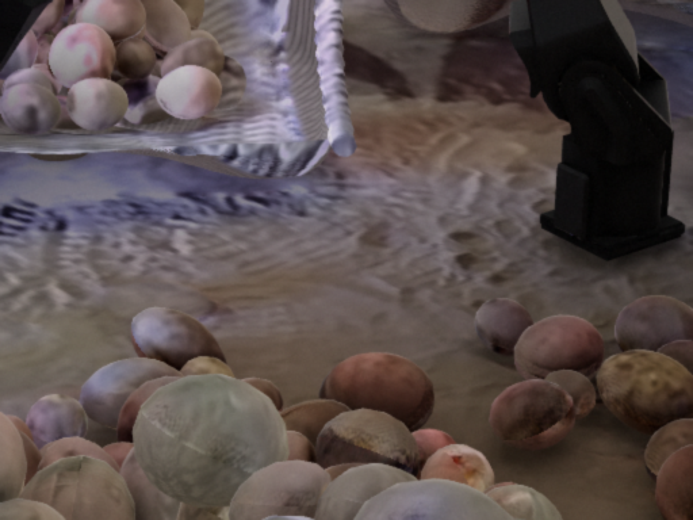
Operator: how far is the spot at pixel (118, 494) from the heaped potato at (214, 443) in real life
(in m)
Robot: 0.18
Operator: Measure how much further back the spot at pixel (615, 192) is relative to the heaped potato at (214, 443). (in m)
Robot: 0.53
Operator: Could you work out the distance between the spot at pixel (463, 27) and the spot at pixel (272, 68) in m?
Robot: 0.15
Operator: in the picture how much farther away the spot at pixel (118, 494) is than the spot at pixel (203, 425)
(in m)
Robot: 0.17
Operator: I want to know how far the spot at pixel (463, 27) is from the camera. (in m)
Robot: 1.91
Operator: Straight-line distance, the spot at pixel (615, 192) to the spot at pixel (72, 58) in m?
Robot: 0.37
